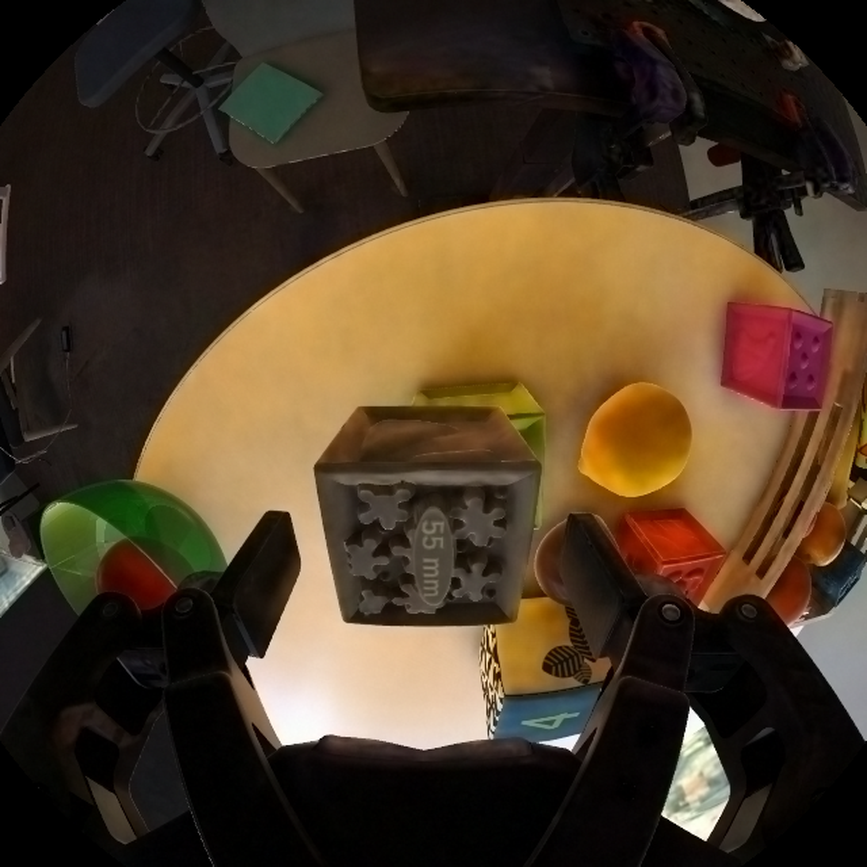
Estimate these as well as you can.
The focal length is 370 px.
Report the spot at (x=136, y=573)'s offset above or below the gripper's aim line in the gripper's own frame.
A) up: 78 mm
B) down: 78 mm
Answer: B) down: 78 mm
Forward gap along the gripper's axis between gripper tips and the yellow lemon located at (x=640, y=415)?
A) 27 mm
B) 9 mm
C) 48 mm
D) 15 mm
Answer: C) 48 mm
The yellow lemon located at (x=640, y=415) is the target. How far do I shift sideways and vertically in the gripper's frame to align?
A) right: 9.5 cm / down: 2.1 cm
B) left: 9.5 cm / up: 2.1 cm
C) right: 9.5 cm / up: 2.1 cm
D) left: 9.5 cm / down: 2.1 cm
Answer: C) right: 9.5 cm / up: 2.1 cm
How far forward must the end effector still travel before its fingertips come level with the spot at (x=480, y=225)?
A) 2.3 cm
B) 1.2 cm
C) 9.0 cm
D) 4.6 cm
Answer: C) 9.0 cm
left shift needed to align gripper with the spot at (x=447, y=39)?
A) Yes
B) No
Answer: B) No
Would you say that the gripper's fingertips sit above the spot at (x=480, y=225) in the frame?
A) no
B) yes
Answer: A) no
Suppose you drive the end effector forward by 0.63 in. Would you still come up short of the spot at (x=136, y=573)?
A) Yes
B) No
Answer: A) Yes
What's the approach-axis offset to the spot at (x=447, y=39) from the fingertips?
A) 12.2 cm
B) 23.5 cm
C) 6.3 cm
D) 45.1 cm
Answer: A) 12.2 cm
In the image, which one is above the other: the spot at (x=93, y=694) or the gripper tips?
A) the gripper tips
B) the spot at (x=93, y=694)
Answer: A) the gripper tips
